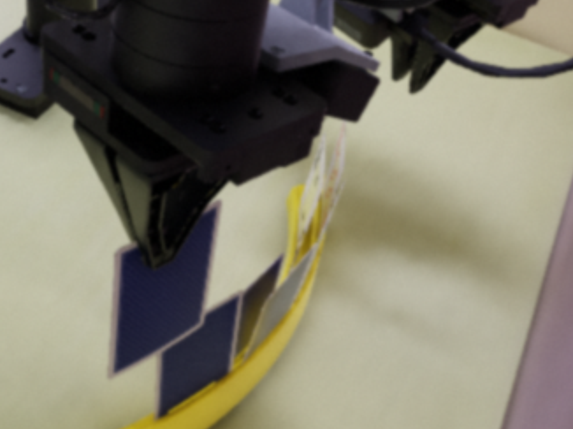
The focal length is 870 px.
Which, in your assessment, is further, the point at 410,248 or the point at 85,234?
the point at 410,248

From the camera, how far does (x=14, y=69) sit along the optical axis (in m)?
0.774

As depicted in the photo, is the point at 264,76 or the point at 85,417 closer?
the point at 264,76

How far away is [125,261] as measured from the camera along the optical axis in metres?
0.385

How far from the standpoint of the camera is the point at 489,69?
1.656 ft

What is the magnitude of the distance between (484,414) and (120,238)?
0.309 metres

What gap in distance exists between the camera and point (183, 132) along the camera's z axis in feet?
1.001

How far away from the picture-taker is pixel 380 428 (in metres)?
0.610

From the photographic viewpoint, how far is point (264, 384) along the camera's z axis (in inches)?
24.37

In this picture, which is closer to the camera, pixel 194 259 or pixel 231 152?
pixel 231 152

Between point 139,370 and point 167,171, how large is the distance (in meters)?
0.310

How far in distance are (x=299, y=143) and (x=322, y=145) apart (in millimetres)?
346

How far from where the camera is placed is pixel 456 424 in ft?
2.046

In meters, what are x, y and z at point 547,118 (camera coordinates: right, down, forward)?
(0.271, -0.099, 0.917)

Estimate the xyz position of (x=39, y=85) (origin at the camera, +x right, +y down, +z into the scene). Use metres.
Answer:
(-0.216, -0.113, 0.765)

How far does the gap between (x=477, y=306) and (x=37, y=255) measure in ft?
1.149

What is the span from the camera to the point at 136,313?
16.28 inches
